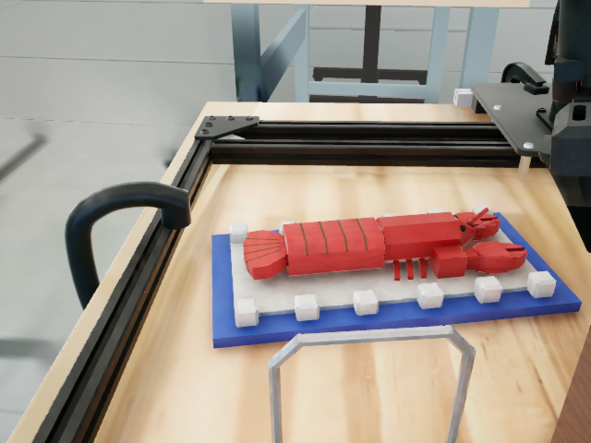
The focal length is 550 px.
Operator: Now find how far the tail fin at (272, 247) is from the lobster tail shell at (324, 243). Report lengths in metres. Digits only.
Robot: 0.035
Operator: How far from the camera would you say the tail fin at (272, 247) is? Report lengths in metres. Digits only.
Robot: 0.368
Operator: The surface at (281, 359) is how far from the camera? Report lengths in metres. Digits only.
Robot: 0.185
